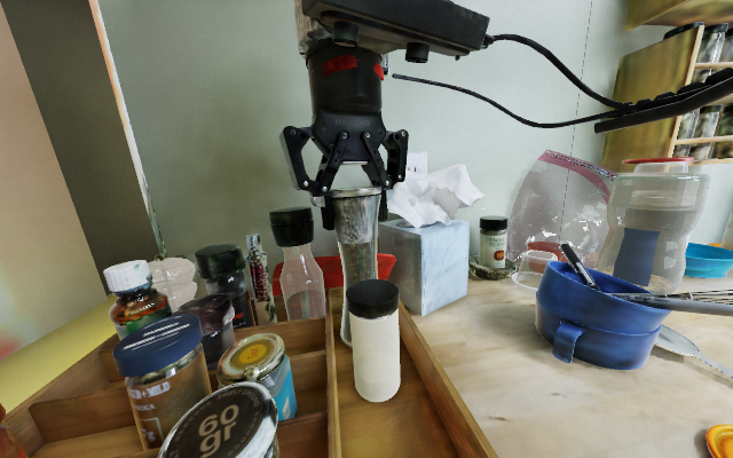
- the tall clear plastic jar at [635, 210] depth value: 11.9 inches
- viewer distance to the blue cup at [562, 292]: 10.2 inches
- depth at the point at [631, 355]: 9.2 inches
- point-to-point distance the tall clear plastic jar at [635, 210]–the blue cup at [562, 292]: 6.8 inches
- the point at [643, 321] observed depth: 8.7 inches
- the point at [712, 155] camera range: 19.6 inches
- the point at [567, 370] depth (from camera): 9.7 inches
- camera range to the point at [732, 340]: 10.6 inches
